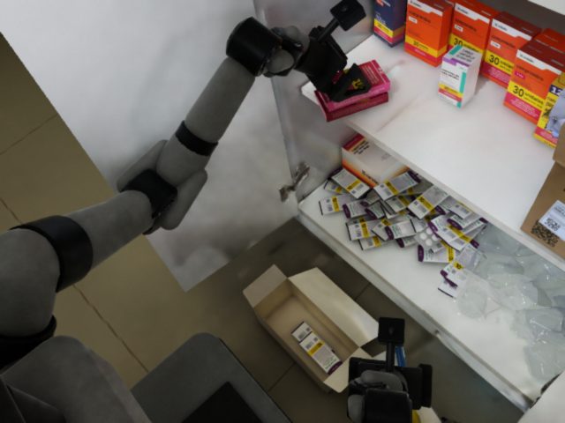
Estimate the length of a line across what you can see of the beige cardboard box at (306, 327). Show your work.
Actual size ≈ 19.2 cm
Opposite edges: (284, 348), (344, 292)
Size in pixels = √((344 − 284)² + (348 − 292)²) = 82 px
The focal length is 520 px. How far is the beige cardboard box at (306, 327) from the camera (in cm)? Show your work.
Depth = focal length × actual size ÷ size in pixels = 520 × 19.2 ÷ 82 = 121.8 cm
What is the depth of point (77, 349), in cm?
55.8
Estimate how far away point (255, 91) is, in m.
0.907
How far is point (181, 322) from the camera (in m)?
1.275
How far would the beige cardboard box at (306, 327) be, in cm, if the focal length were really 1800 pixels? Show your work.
Depth = focal length × actual size ÷ size in pixels = 1800 × 19.2 ÷ 82 = 421.5 cm
